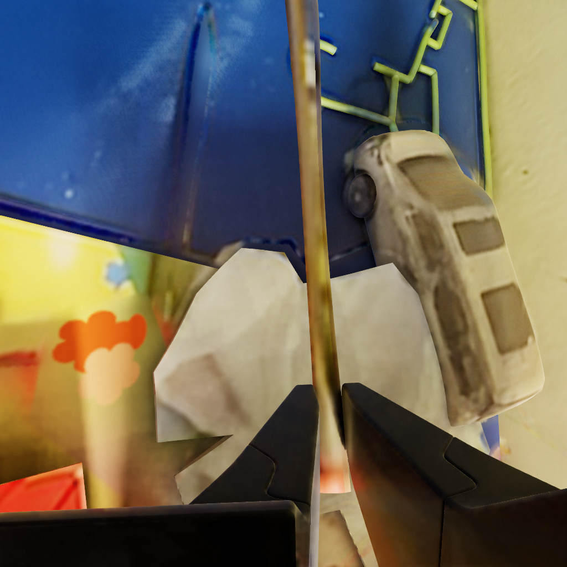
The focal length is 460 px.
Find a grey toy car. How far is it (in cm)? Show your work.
Pixel: (475, 300)
Edge pixels: (387, 132), (515, 406)
Apparent size = sqrt((515 - 387)^2 + (406 - 132)^2) = 302 px
Physical size ≈ 16.7 cm
Distance = focal length * physical size / apparent size = 460 * 16.7 / 302 = 25.4 cm
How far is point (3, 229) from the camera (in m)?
0.199
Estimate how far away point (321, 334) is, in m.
0.109
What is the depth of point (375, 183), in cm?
27.3
